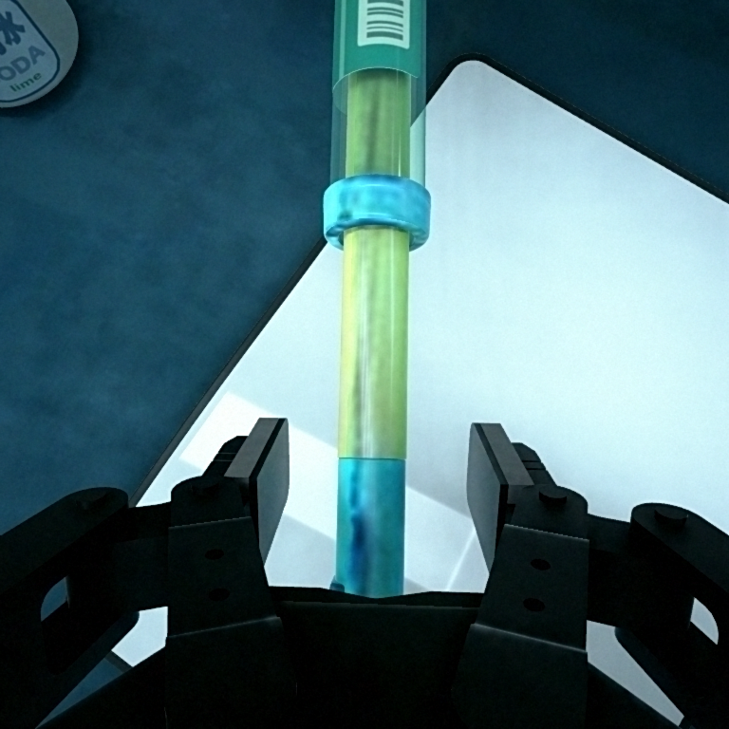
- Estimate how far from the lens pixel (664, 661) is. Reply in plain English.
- Roughly 9.9cm.
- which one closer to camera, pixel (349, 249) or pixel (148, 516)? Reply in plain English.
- That would be pixel (148, 516).
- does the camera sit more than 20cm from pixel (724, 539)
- no
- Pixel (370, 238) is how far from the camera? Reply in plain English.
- It's about 15.6cm away.
